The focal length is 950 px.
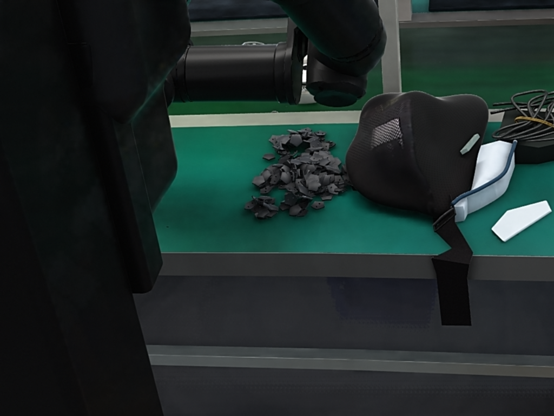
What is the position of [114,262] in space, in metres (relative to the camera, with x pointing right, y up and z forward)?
(-0.164, -0.055, 0.963)

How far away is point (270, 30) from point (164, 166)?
920mm

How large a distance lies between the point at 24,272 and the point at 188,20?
1.174 feet

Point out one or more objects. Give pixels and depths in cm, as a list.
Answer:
- flat white slab (530, 212): 129.8 cm
- black mesh bag (403, 149): 133.3 cm

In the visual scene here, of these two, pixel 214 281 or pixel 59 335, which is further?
pixel 214 281

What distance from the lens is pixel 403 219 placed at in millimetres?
1320

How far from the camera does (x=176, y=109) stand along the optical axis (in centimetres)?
169.0

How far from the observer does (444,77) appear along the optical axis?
5.511 feet

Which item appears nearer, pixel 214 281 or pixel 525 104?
pixel 525 104

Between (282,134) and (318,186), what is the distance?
0.193 m

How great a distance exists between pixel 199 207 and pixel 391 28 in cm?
40.3

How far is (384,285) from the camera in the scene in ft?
7.657

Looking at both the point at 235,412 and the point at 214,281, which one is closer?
the point at 235,412

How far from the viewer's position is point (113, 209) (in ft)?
3.129

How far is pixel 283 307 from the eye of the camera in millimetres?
2307

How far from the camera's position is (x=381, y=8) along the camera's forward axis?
1.450m

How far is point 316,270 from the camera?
1.293 metres

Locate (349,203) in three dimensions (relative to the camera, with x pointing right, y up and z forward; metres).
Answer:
(0.104, 0.007, 1.365)
